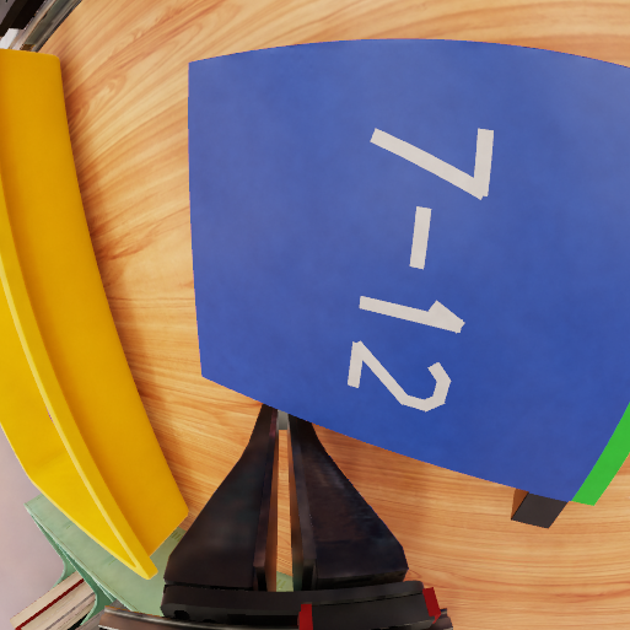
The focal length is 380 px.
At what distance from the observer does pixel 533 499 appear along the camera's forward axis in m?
0.092

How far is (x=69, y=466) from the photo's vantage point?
338mm

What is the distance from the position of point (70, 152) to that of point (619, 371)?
0.885 feet

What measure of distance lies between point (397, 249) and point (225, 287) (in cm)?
5.5

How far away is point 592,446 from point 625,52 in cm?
11.0

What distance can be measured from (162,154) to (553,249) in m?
0.160

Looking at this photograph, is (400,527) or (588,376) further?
(400,527)

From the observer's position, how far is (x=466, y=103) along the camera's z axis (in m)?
0.067

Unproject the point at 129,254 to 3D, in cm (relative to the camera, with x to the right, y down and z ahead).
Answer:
(-10.1, -3.2, 19.1)

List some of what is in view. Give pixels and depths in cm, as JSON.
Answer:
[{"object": "yellow bin", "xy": [4, 144], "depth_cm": 14.2}, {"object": "box", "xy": [435, 294], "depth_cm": 8.6}]

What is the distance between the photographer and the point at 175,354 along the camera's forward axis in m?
0.200

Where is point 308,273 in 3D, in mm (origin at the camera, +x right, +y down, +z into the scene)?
(-2, -11, 100)

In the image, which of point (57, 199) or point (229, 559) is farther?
point (57, 199)

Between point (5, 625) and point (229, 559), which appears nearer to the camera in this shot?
point (229, 559)

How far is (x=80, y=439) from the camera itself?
177mm

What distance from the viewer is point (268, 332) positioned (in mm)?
114

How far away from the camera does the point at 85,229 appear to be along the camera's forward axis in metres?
0.197

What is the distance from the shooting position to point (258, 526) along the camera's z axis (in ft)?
0.287
